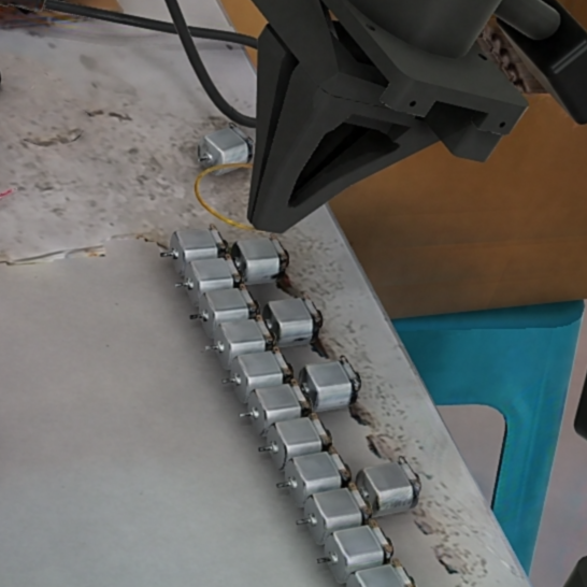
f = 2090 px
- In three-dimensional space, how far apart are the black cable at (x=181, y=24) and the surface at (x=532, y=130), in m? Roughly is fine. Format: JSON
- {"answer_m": 0.5}
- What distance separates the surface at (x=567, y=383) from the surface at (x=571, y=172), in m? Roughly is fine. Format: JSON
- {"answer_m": 0.2}
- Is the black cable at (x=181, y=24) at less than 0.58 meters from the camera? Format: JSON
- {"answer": false}
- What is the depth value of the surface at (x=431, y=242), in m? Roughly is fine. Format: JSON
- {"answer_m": 1.4}
